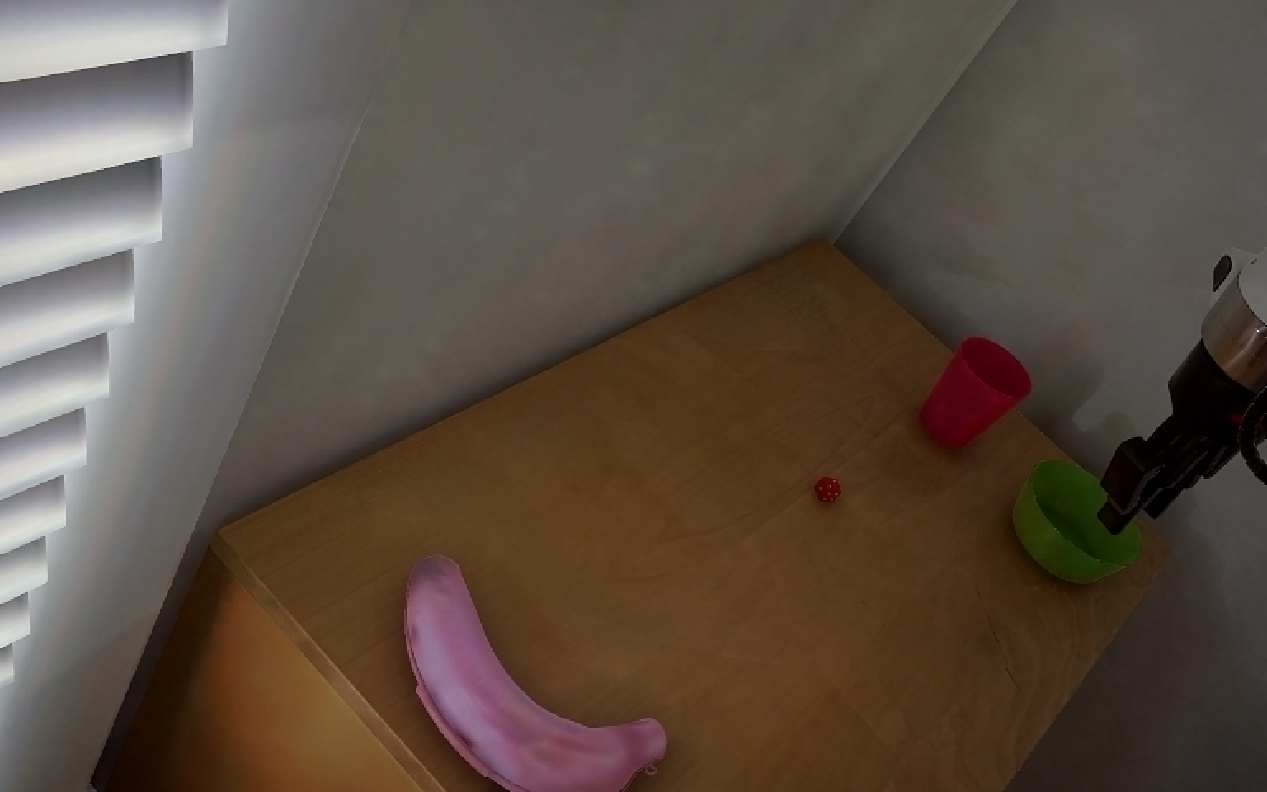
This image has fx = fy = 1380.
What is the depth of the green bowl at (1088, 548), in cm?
117.7
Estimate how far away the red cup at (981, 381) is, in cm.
129.5
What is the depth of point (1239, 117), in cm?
122.4
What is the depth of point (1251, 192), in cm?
123.9
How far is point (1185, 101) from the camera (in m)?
1.247
